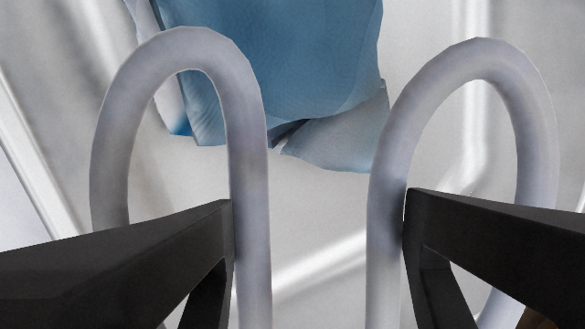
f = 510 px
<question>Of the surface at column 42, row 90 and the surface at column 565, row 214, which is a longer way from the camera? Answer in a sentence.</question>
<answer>It's the surface at column 42, row 90.</answer>
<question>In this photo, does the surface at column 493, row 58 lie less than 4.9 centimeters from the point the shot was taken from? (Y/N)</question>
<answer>N</answer>
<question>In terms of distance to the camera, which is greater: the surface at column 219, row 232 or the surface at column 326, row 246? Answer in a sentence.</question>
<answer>The surface at column 326, row 246 is the more distant one.</answer>
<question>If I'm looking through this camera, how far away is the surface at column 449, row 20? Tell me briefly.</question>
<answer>Around 28.7 centimeters.</answer>
